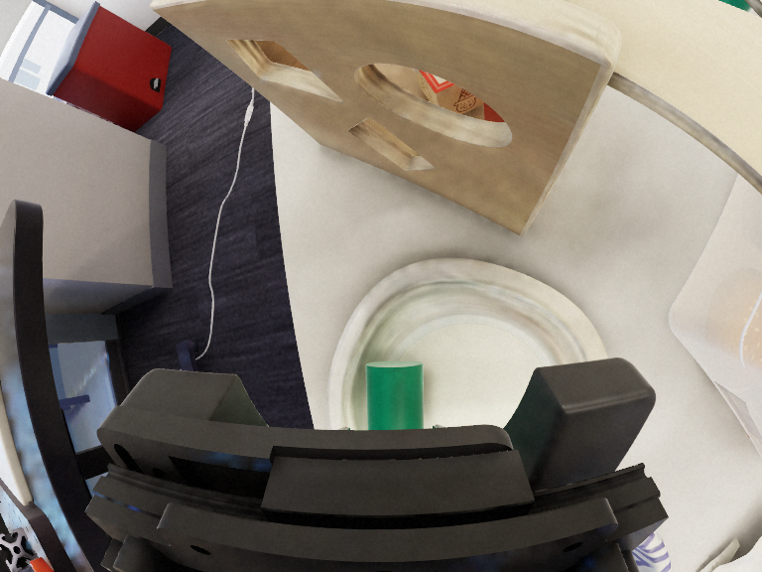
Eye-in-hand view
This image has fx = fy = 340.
> The surface at (249, 82) or the surface at (507, 357): which one is nearer the fingertips?
the surface at (507, 357)
> What's the left-right and up-down distance between where the gripper is pointing and the surface at (483, 338)?
right 48 millimetres / up 31 millimetres
> In this picture, how far from the camera is the surface at (483, 338)?
approximately 168 millimetres
